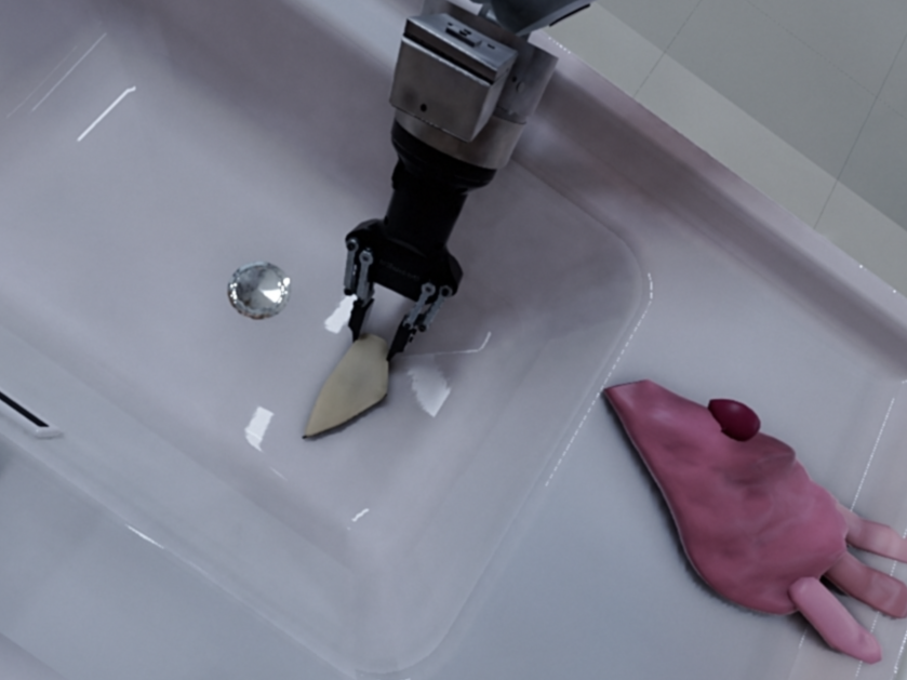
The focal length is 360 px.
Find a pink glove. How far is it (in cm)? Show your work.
Pixel: (724, 465)
Endpoints: (610, 403), (867, 605)
Size in pixels = sqrt((867 - 610)^2 + (605 - 403)^2) = 327 px
Real size ≈ 19.9 cm
Distance = focal length * real size / size in pixels = 360 * 19.9 / 327 = 21.9 cm
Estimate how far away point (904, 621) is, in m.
0.213
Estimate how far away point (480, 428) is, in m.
0.329
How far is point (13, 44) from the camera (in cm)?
30.5
